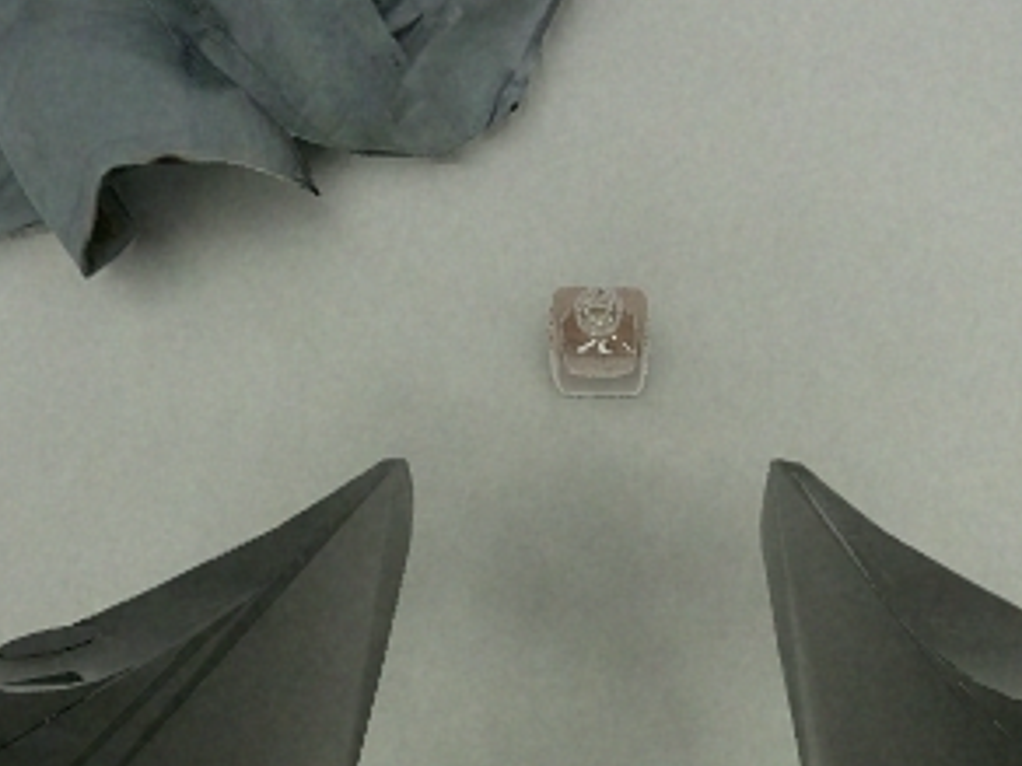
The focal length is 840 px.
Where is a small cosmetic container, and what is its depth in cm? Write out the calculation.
Pixel: (589, 337)
Edge pixels: (550, 341), (647, 341)
Span in the image = 647 - 550 = 97 px
True span ≈ 2.5 cm
Depth = focal length × true span / span in the image = 840 × 2.5 / 97 = 21.6 cm
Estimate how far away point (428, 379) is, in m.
0.250
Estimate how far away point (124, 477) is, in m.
0.240
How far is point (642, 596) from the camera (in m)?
0.228
